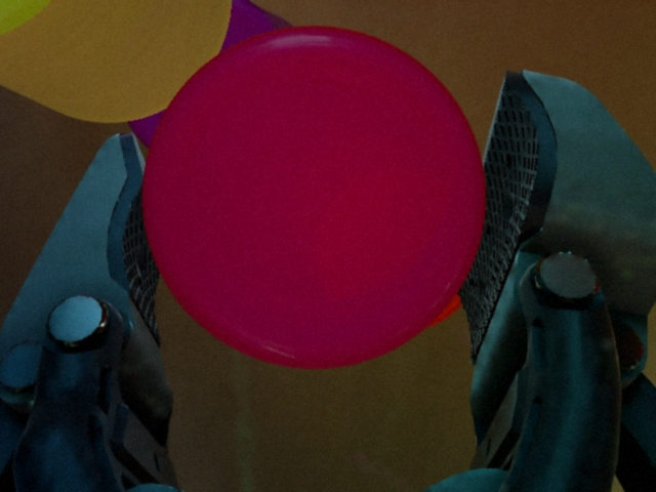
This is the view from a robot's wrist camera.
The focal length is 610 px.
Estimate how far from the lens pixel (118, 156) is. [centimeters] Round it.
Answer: It's roughly 11 cm from the lens.
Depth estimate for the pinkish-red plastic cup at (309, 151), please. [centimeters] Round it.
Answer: Estimated at 10 cm.
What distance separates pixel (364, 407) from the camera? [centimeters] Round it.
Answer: 30 cm from the camera.
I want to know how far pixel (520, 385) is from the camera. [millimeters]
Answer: Roughly 74 mm.
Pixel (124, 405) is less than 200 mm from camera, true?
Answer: Yes
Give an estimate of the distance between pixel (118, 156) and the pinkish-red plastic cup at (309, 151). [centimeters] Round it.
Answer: About 4 cm.
